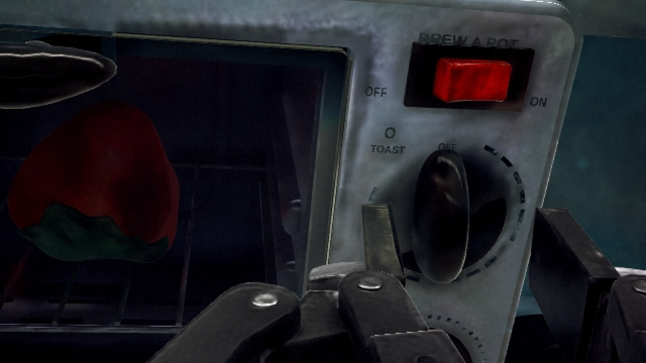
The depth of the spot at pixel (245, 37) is 16 centimetres.
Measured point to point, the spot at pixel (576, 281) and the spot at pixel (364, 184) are 6 centimetres apart.
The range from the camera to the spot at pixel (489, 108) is 18 centimetres.
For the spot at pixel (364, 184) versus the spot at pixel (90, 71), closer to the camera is the spot at pixel (90, 71).
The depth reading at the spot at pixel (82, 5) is 16 centimetres.
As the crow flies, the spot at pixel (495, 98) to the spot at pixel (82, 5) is 10 centimetres.
